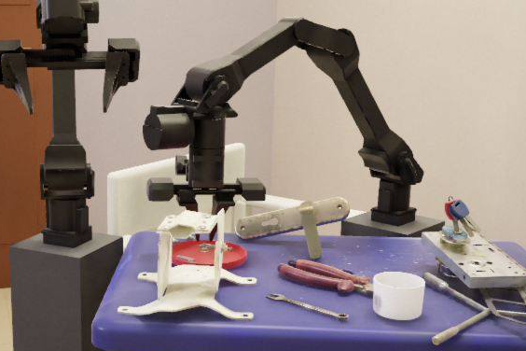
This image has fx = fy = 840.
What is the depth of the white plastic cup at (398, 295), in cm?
107.5
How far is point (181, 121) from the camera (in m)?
1.27
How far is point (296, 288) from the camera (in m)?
1.21
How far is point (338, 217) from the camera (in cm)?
139.9
